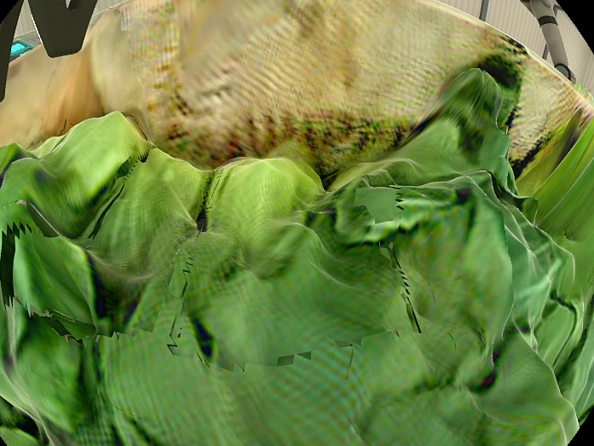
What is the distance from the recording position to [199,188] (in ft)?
0.411

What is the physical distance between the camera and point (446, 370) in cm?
4.2

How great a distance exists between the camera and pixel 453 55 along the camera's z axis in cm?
8.9

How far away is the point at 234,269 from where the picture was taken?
67 mm

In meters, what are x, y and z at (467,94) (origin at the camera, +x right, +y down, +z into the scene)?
(0.091, -0.069, 0.095)

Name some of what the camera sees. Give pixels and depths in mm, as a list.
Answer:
- bok choy (78,184): 75 mm

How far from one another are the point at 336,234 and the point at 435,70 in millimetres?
106

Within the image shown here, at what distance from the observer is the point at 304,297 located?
6.0cm

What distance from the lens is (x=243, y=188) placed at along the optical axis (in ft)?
0.337

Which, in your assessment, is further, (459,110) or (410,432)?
(459,110)

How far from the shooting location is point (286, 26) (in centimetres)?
9.1

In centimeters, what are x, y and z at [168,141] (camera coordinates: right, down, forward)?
(-8.4, -5.5, 13.9)

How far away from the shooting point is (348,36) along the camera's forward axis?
0.093 metres

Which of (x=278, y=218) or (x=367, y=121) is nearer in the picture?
(x=278, y=218)

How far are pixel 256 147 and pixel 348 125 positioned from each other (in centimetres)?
5.7

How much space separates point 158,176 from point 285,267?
95 millimetres

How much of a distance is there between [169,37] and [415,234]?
0.490ft
